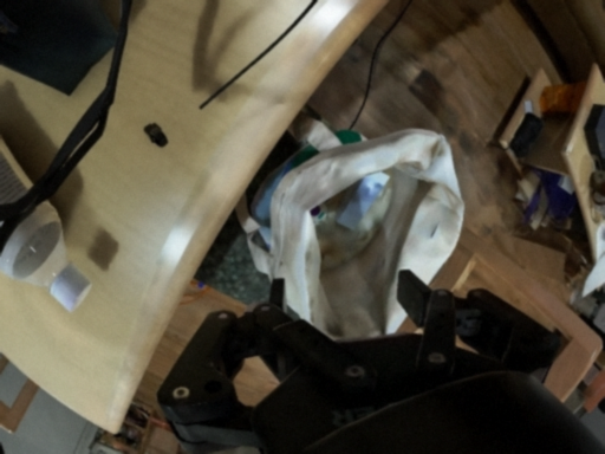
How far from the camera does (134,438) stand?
1.085 meters

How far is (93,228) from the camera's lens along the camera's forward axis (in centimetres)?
16.2

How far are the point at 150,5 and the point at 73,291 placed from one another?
20.0 cm

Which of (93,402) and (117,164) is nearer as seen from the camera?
(117,164)

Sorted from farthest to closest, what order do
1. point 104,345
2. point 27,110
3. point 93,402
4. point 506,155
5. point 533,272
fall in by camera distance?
point 533,272, point 506,155, point 93,402, point 104,345, point 27,110

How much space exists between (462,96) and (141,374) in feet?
4.099

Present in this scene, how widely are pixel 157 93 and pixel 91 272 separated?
155 mm

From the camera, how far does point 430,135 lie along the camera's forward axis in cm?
25.8

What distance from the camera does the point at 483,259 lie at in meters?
0.421

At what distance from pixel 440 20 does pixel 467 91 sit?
31.7cm

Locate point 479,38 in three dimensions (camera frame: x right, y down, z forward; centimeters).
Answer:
(76.0, -81.0, 76.1)

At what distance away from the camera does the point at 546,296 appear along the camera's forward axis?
0.284 metres

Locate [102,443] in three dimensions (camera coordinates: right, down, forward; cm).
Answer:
(-121.4, 131.4, 89.1)

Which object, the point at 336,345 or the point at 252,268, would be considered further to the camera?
the point at 252,268

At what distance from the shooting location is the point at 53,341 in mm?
200

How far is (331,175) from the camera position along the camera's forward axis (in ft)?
0.833

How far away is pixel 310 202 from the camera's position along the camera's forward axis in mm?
237

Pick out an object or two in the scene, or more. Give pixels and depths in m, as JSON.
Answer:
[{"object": "box", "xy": [592, 146], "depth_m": 0.487}]
